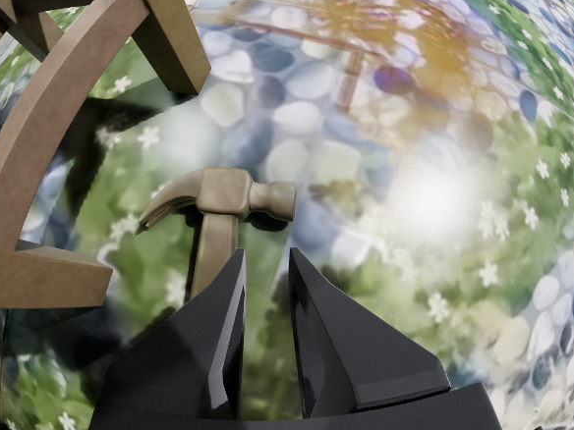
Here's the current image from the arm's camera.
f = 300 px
> Which has the larger depth value, point x=15, y=292 or point x=305, y=396?
Point x=15, y=292 is further away.
> Which has the larger depth value, point x=74, y=266 or point x=108, y=273?
Point x=108, y=273 is further away.
> Which has the larger depth value, point x=42, y=283 or point x=81, y=18?
Point x=42, y=283 is further away.
> What's the range from the camera to point x=108, y=415?
I'd say 3.3 centimeters.
> Tell me how far it is between point x=108, y=273 and point x=15, y=292.
About 9.8 centimeters.
> If I drew a straight line from point x=81, y=18 to point x=108, y=415, how long would it be?
About 18.5 centimeters, straight-line.
